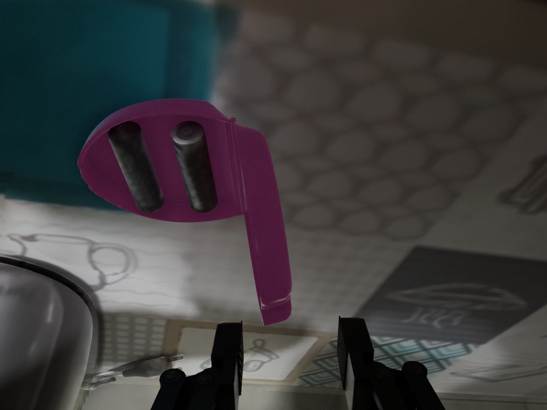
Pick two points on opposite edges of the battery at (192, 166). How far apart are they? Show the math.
Physical span ≈ 1.3 cm
Opposite edges: (180, 170), (210, 162)
Span in the image = √((210 − 180)² + (170 − 162)²) = 31 px
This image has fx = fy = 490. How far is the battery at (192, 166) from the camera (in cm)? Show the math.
Distance = focal length × physical span / span in the image = 490 × 1.3 / 31 = 20.5 cm
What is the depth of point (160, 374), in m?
0.420
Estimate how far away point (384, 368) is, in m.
0.145
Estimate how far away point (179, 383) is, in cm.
14.2
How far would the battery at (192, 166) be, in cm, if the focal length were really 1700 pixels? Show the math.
Distance = focal length × physical span / span in the image = 1700 × 1.3 / 31 = 71.3 cm
